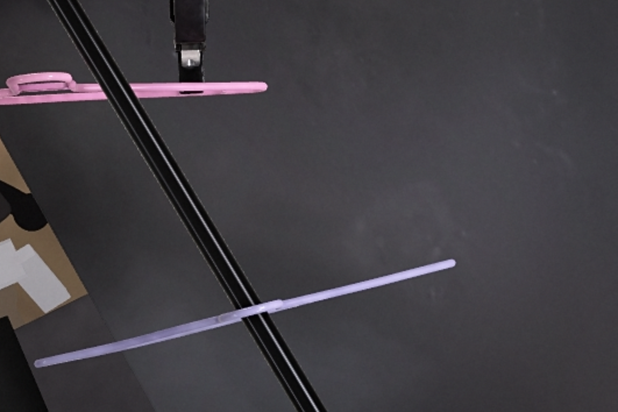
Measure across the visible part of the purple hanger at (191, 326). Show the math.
Physical size ≈ 38.3 cm
Endpoints: (35, 366), (454, 261)
Size in the image = √((454 - 35)² + (366 - 261)²) = 432 px
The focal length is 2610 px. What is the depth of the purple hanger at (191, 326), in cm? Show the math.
Depth = focal length × physical size / size in the image = 2610 × 38.3 / 432 = 231.4 cm
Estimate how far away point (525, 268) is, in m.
2.923
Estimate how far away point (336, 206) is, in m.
2.921
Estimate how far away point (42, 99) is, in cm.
231.9
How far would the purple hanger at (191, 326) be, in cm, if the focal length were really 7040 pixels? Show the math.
Depth = focal length × physical size / size in the image = 7040 × 38.3 / 432 = 624.1 cm
